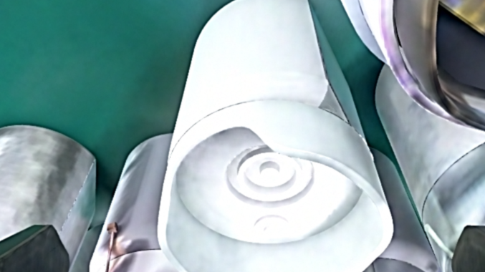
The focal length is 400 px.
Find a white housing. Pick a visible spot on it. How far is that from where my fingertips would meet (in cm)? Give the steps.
Where the fingertips would meet: pixel (259, 246), depth: about 9.4 cm
White housing: pixel (262, 155), depth: about 16.0 cm
Forward = object depth - fingertip depth = 16.0 - 9.4 = 6.6 cm
Right of the fingertips: about 0.2 cm
Down from the fingertips: about -2.2 cm
Distance = sqrt(forward^2 + right^2 + down^2) = sqrt(6.6^2 + 0.2^2 + (-2.2)^2) = 7.0 cm
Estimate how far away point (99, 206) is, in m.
0.310
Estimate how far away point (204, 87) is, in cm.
15.0
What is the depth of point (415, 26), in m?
0.078
